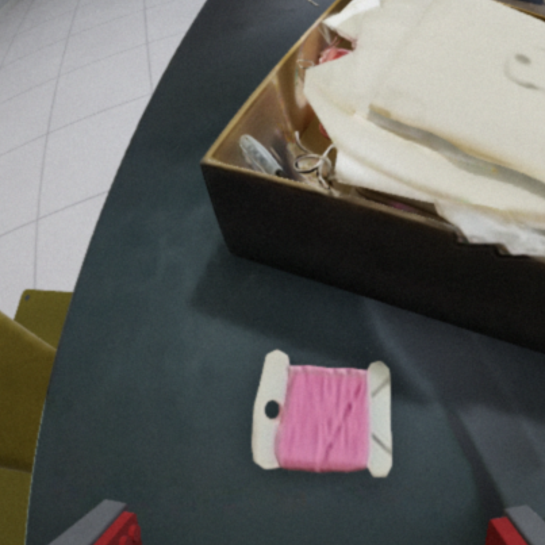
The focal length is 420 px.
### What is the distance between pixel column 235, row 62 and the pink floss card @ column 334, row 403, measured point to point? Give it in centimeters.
~19.5 centimeters

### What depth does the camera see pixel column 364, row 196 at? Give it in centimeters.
~14.0 centimeters

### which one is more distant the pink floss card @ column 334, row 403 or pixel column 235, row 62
pixel column 235, row 62

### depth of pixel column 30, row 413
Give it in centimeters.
~36.2 centimeters

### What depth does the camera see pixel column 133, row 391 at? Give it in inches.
~5.4 inches

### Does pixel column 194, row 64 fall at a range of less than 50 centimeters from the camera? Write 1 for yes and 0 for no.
1

